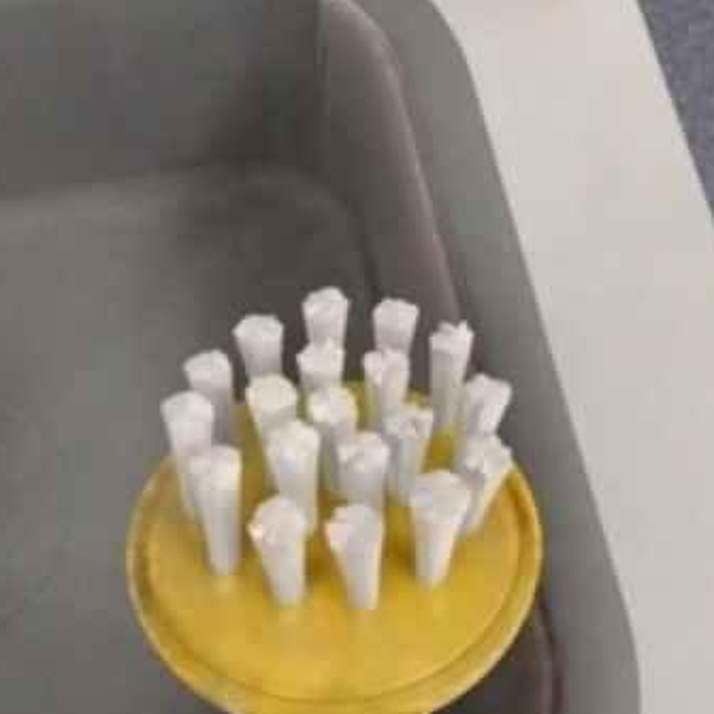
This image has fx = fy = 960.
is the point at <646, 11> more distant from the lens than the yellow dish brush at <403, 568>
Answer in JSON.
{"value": true}
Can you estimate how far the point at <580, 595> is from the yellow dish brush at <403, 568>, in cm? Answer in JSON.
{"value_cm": 6.0}
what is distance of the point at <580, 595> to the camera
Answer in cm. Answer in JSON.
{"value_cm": 14.2}
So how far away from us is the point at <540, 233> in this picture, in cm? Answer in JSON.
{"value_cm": 16.6}
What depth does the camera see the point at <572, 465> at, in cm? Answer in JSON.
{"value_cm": 14.8}
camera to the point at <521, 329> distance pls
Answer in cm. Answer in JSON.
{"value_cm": 15.5}
